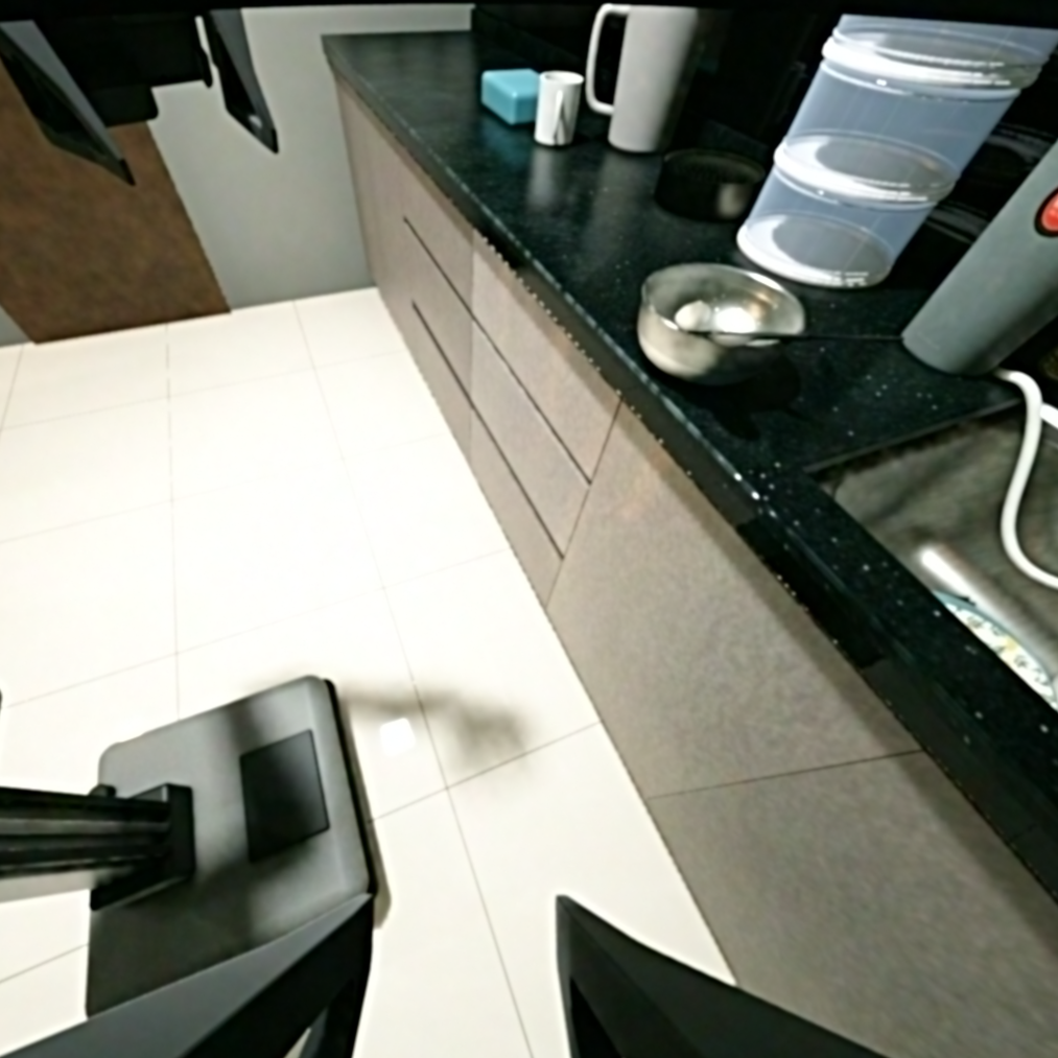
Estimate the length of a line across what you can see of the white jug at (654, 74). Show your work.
True size ~ 22.2 cm
Opposite edges: (589, 52), (690, 87)
Size in pixels = sqrt((690 - 589)**2 + (87 - 52)**2) = 107 px
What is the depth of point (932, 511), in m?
0.656
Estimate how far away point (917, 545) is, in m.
0.683
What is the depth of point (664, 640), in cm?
70.2
